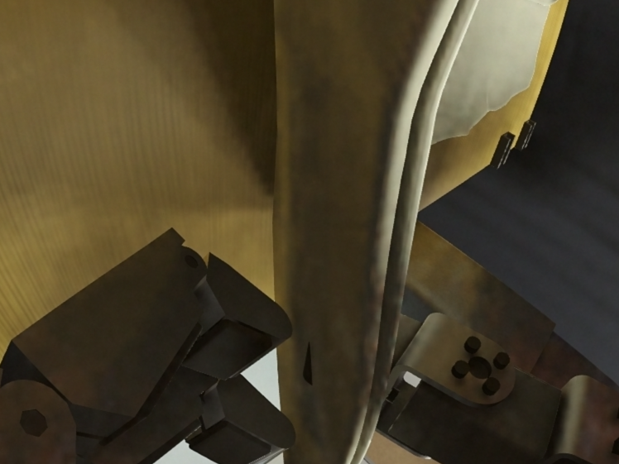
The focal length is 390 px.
Operator: what depth is the point at (x=463, y=278) at
(Unit: mm) Leave out the unit.
Robot: 569
Operator: Which one's further back, the point at (x=523, y=189) or the point at (x=208, y=212)?
Robot: point at (x=523, y=189)
Operator: the depth at the point at (x=234, y=120) in mm? Leave out the unit.
Robot: 260
Operator: the point at (x=448, y=238) or the point at (x=282, y=43) nearer to camera
Robot: point at (x=282, y=43)
